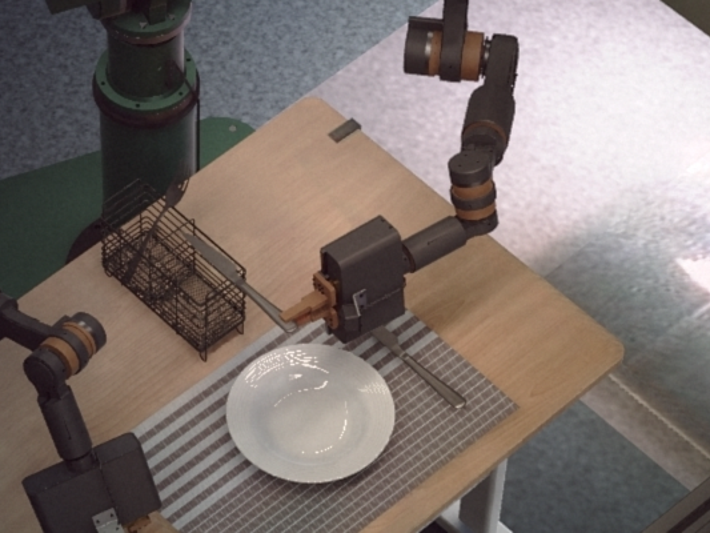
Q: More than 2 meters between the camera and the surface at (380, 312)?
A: Yes.
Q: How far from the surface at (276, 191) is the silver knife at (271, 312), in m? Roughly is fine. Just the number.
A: 0.5
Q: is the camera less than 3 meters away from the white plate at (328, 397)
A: No.
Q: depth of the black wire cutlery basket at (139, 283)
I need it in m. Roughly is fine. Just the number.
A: 3.9
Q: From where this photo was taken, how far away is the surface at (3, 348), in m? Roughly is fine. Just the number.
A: 3.9
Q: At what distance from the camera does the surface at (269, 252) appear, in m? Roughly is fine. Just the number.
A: 4.0
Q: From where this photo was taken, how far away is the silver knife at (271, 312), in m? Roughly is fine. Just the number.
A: 3.6
